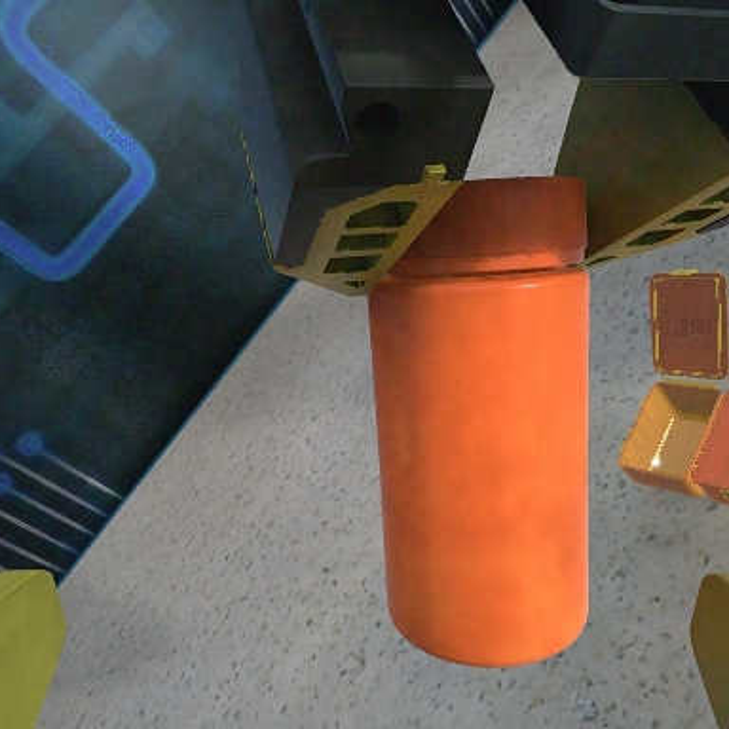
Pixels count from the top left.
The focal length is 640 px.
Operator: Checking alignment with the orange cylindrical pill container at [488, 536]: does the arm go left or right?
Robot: right
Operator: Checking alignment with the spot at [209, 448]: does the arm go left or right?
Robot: left
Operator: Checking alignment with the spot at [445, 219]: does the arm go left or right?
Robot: right
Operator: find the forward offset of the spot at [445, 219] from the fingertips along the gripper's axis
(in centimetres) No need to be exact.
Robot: 6
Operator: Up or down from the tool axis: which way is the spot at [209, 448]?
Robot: down
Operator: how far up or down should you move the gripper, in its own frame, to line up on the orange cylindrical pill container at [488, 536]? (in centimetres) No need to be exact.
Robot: down by 2
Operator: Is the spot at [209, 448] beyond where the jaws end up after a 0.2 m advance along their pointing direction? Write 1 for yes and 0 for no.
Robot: 1
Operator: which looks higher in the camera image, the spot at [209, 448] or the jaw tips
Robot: the spot at [209, 448]
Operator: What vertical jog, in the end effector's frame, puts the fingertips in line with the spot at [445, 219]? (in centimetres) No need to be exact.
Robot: up by 4
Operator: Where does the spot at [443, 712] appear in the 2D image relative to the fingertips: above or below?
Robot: below
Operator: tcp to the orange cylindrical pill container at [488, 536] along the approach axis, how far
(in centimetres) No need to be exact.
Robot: 4
